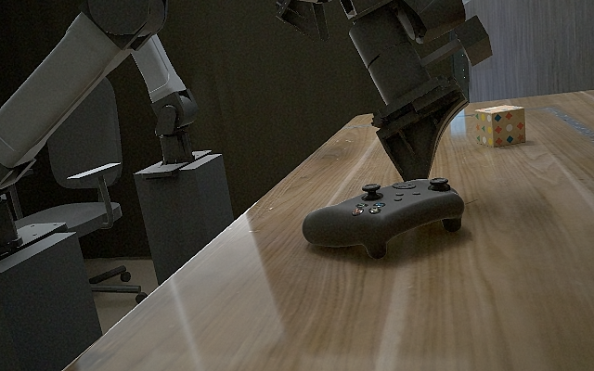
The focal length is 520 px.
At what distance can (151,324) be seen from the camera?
0.405 meters

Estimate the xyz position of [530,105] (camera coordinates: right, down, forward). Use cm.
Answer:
(53.6, -18.4, 119.8)

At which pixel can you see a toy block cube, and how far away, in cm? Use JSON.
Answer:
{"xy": [491, 129], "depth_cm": 82.3}

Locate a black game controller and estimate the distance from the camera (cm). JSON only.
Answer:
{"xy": [389, 202], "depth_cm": 47.5}

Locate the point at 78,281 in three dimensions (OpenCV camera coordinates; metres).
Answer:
(-0.293, 0.129, 0.701)

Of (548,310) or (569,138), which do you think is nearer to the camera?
(548,310)

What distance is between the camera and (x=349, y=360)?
0.320 m

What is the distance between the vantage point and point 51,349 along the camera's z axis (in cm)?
64.7

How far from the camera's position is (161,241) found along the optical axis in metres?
1.104

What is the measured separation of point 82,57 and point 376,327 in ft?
1.440

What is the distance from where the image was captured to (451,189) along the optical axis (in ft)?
1.630

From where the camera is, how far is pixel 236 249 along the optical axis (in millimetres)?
543

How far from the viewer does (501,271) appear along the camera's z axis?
40.7cm

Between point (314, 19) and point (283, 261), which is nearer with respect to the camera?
point (283, 261)

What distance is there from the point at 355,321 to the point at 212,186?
0.781 metres

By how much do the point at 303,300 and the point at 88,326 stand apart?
0.434m

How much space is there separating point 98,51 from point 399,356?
1.491ft

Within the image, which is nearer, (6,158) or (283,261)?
(283,261)

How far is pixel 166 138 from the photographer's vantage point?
107.8 cm
